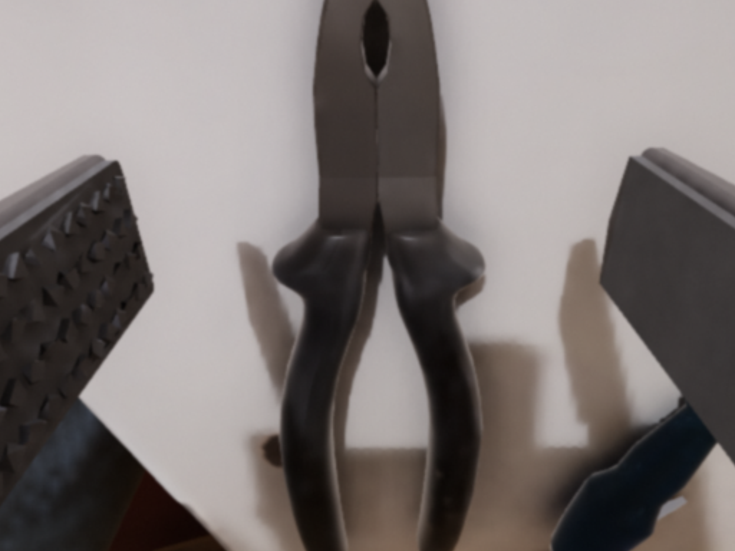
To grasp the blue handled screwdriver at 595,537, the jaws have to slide right.
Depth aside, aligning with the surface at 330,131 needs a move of 0.4 inches left and 0.4 inches up.
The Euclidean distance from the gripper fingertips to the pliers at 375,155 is 1.1 inches.
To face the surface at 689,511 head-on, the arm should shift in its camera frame down.
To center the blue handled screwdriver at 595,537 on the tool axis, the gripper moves 3.0 inches right and 5.2 inches down.
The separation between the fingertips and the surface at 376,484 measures 5.4 inches.
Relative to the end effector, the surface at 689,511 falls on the right.
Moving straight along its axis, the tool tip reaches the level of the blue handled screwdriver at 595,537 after 1.0 inches.
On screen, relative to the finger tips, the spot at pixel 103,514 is lower.
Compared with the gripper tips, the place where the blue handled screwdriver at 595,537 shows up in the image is lower.
